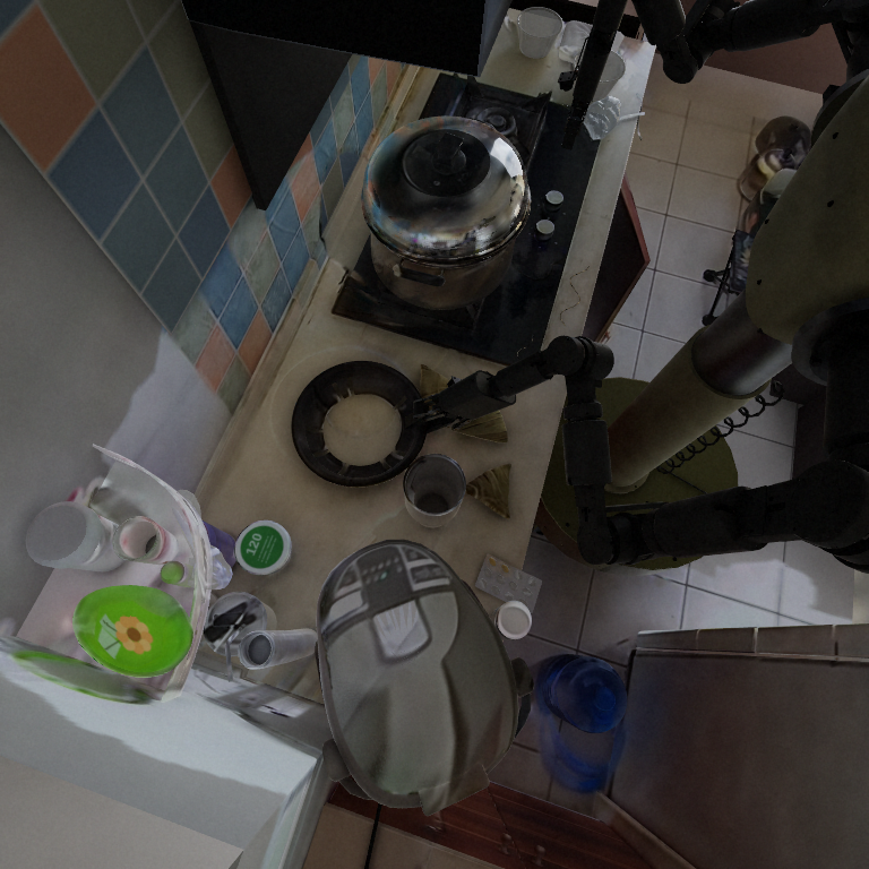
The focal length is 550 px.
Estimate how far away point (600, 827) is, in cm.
137.3
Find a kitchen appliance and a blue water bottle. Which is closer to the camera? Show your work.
Kitchen appliance: at (407, 686), depth: about 58.2 cm
Blue water bottle: at (577, 706), depth: about 139.3 cm
Depths: 58.2 < 139.3
Closer to the camera: kitchen appliance
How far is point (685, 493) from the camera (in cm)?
153.4
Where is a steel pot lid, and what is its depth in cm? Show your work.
Location: (461, 192)
Edges: (362, 190), (529, 190)
Size in the image = 529 - 362 = 167 px
Physical size: about 29.3 cm
Depth = focal length * physical size / size in the image = 550 * 29.3 / 167 = 96.5 cm
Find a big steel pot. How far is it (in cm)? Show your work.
Location: (435, 291)
Edges: (374, 268), (505, 276)
Size in the image = sqrt((505 - 374)^2 + (276 - 268)^2) = 131 px
Physical size: about 26.2 cm
Depth = focal length * physical size / size in the image = 550 * 26.2 / 131 = 110.0 cm
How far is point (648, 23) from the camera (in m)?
0.953
